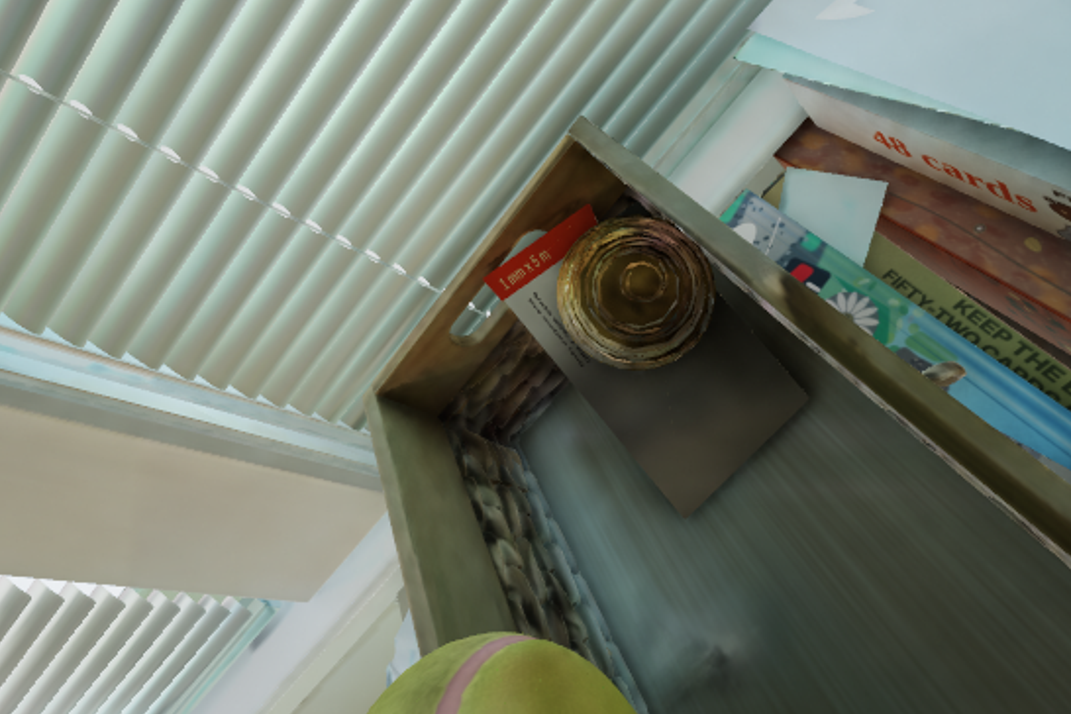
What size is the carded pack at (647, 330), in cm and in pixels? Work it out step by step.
Actual size ≈ 14.1 cm
Endpoints: (559, 225), (751, 454)
Apparent size = √((751 − 559)² + (454 − 225)²) = 299 px
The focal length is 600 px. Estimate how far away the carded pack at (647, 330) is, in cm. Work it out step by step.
Distance = focal length × actual size ÷ apparent size = 600 × 14.1 ÷ 299 = 28.3 cm
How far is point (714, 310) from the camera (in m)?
0.279
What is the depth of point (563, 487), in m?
0.351
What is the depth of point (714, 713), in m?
0.248
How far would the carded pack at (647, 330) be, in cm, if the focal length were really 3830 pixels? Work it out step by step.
Distance = focal length × actual size ÷ apparent size = 3830 × 14.1 ÷ 299 = 180.6 cm
